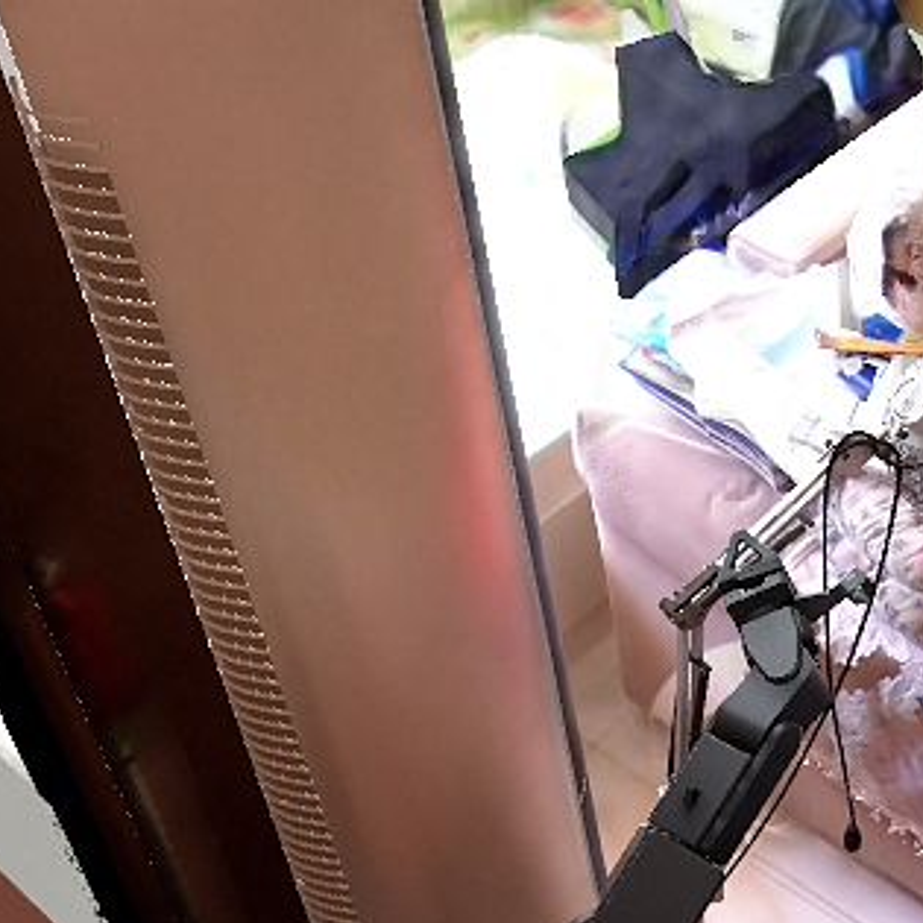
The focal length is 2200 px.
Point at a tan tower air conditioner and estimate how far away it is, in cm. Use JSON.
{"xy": [288, 376], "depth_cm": 198.5}
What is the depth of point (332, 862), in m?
2.53
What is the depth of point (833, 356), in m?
2.83
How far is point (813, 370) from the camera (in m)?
2.83
